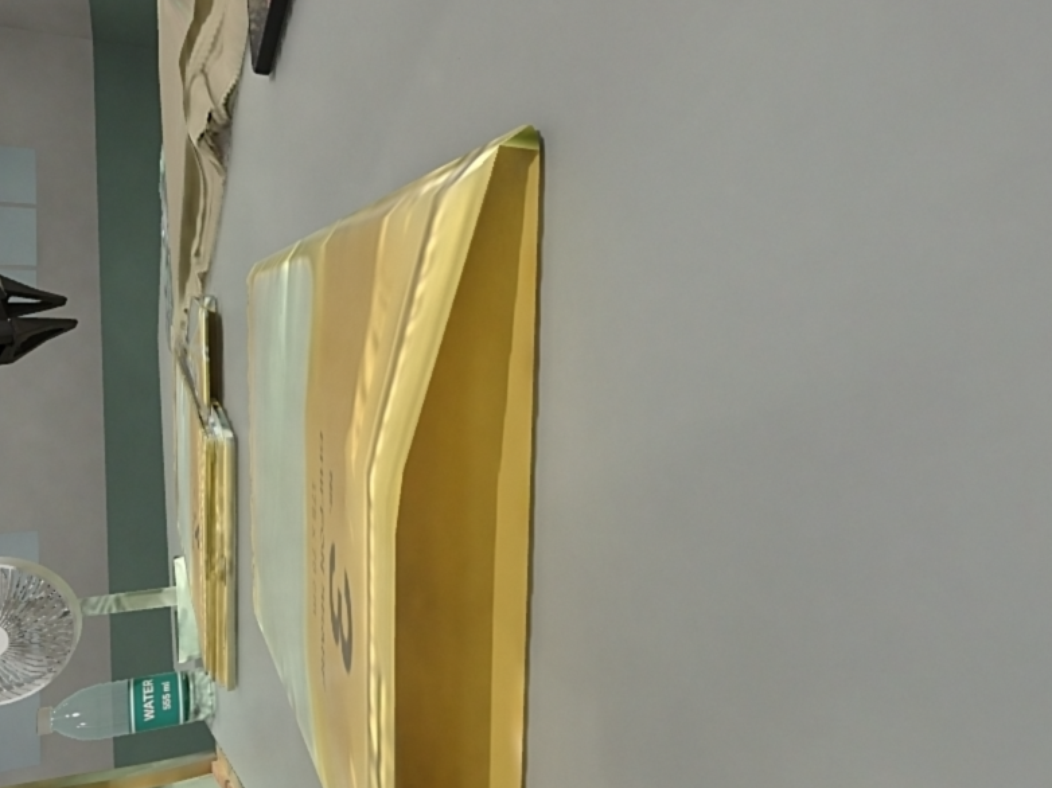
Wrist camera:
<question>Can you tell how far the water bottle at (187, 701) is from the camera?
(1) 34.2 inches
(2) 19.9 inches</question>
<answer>1</answer>
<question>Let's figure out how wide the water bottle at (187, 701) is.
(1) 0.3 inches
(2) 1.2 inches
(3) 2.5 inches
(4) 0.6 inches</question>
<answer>3</answer>
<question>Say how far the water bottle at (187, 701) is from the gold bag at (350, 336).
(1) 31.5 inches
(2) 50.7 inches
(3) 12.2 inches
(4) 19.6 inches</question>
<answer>1</answer>
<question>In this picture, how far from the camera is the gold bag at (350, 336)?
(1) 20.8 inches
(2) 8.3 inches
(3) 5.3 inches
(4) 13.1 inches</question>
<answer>2</answer>
